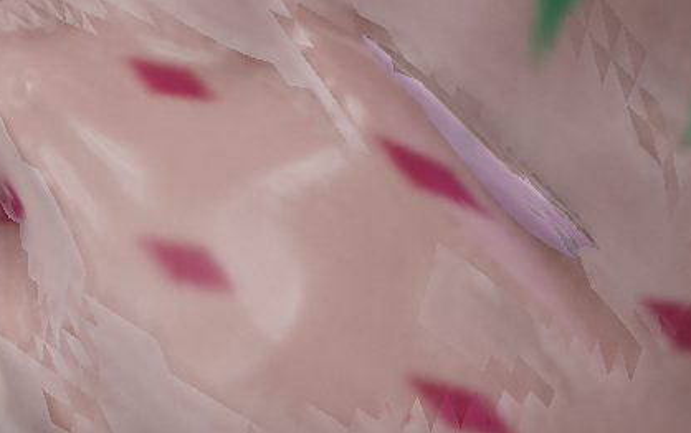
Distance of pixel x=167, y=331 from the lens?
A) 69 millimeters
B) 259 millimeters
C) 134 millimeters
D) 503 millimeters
A

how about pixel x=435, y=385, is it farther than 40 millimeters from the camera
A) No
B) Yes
B

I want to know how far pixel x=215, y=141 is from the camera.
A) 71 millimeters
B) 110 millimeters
A

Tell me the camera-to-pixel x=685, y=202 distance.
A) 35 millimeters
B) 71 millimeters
B

